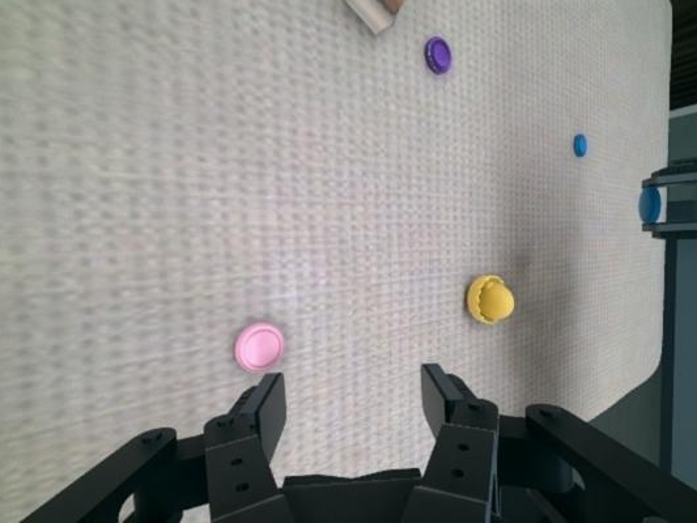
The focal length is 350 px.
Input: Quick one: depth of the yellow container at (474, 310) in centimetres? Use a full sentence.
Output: Along the camera's viewing axis, the yellow container at (474, 310) is 32.7 cm out.
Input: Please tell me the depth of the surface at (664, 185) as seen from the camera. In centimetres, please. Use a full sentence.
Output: The camera is separated from the surface at (664, 185) by 25.2 cm.
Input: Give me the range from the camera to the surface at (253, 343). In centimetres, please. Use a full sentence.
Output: Measured from the camera, the surface at (253, 343) is 21.4 cm away.
